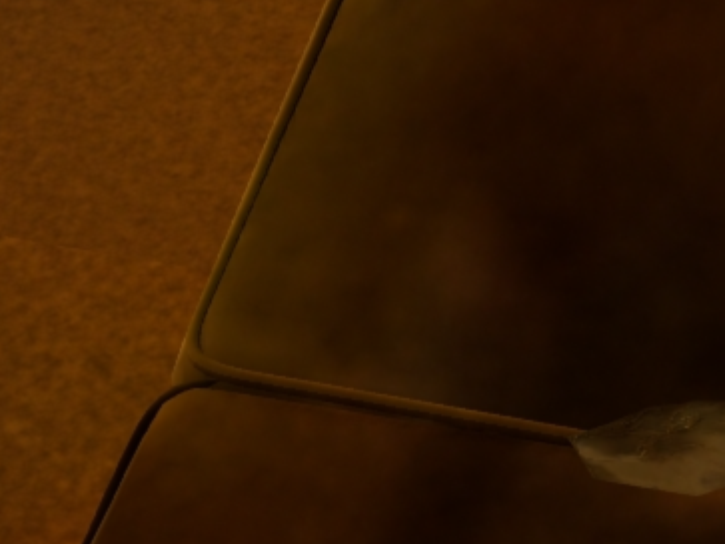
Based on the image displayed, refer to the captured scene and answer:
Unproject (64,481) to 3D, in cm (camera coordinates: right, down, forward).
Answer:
(-16.3, 11.5, 161.9)

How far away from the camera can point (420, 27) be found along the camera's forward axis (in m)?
1.11

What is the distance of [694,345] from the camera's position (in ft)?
3.25

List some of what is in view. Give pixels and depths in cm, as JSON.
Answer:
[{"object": "translucent plastic scrap", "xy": [706, 447], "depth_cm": 94.0}]

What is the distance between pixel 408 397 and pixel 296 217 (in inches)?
3.65

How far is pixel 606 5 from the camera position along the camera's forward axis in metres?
1.09

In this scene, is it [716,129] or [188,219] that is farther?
[188,219]

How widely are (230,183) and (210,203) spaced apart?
1.9cm

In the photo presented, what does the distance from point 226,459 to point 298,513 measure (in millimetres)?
36

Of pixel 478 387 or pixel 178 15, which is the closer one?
pixel 478 387

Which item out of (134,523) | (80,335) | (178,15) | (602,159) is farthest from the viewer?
(178,15)

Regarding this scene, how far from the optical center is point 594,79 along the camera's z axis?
1071 mm

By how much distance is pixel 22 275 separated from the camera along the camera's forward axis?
1.72m

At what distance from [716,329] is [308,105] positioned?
0.628 ft

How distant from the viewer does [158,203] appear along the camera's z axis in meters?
1.75

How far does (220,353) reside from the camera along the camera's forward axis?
40.29 inches

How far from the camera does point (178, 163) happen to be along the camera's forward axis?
176.4 cm

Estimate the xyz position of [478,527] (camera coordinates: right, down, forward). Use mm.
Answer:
(38, 83, 959)
